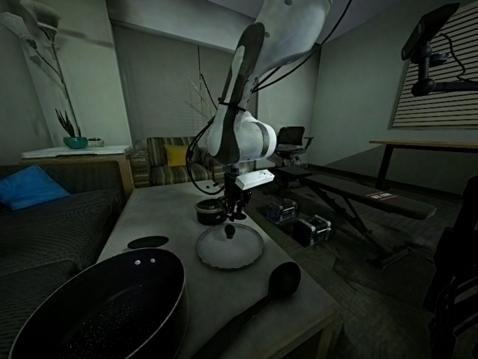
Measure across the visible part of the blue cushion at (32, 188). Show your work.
Physical size ≈ 22.4 cm
Opposite edges: (27, 167), (37, 203)
Apparent size = √((37 − 27)² + (203 − 167)²) = 37 px
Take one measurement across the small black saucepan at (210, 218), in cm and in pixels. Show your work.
Physical size ≈ 13.2 cm
Opposite edges: (196, 218), (227, 218)
Apparent size = 227 − 196 = 31 px
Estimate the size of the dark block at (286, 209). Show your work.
Physical size ≈ 32.2 cm
Opposite edges: (266, 215), (297, 206)
Apparent size = √((297 − 266)² + (215 − 206)²) = 32 px
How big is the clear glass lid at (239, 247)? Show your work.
Physical size ≈ 22.5 cm
Opposite edges: (196, 247), (263, 247)
Apparent size = 263 − 196 = 67 px
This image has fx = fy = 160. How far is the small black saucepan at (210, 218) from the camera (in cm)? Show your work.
Depth = focal length × physical size ÷ apparent size = 160 × 13.2 ÷ 31 = 68.1 cm
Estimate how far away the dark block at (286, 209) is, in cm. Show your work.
Depth = focal length × physical size ÷ apparent size = 160 × 32.2 ÷ 32 = 161.0 cm
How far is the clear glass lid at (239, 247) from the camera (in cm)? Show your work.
Depth = focal length × physical size ÷ apparent size = 160 × 22.5 ÷ 67 = 53.7 cm
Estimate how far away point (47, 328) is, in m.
0.261
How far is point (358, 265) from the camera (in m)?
1.019
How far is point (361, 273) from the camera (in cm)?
96.5
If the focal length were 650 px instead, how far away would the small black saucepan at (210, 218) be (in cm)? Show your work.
Depth = focal length × physical size ÷ apparent size = 650 × 13.2 ÷ 31 = 276.8 cm
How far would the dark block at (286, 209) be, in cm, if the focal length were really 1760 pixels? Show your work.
Depth = focal length × physical size ÷ apparent size = 1760 × 32.2 ÷ 32 = 1771.0 cm
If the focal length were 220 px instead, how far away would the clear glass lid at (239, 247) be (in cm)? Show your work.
Depth = focal length × physical size ÷ apparent size = 220 × 22.5 ÷ 67 = 73.9 cm
